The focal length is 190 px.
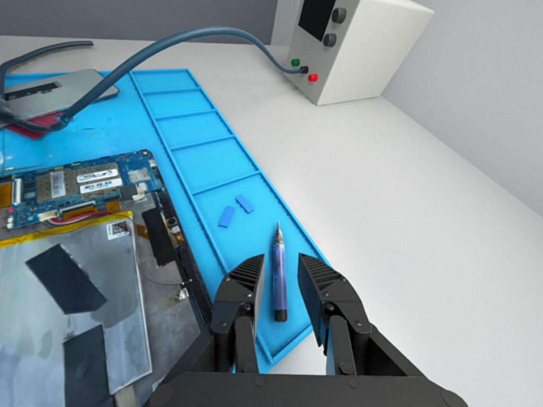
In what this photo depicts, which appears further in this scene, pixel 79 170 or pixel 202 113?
pixel 202 113

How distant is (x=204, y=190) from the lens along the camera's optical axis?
213 millimetres

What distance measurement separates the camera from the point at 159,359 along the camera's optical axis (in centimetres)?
12.7

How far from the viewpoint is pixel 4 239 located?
142 mm

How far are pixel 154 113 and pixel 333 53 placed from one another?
0.304 meters

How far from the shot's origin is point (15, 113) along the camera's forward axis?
21.5 centimetres

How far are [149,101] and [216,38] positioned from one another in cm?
62.6

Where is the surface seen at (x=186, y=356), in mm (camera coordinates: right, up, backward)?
(-33, -58, -71)

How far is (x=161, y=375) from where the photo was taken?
0.406 feet

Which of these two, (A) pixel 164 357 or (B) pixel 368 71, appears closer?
(A) pixel 164 357

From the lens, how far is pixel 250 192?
22.9cm

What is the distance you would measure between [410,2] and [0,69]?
636 mm

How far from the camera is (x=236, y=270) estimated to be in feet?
0.435

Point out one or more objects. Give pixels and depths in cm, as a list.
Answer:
- thick dark cable (185, 34): 16.1 cm
- blue handled precision screwdriver (278, 265): 17.7 cm

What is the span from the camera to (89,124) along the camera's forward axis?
0.234 metres

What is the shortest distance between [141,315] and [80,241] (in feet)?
0.264

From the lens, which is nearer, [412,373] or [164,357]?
[412,373]

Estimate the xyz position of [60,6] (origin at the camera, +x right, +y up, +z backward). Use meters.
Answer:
(-0.540, 0.502, -0.478)
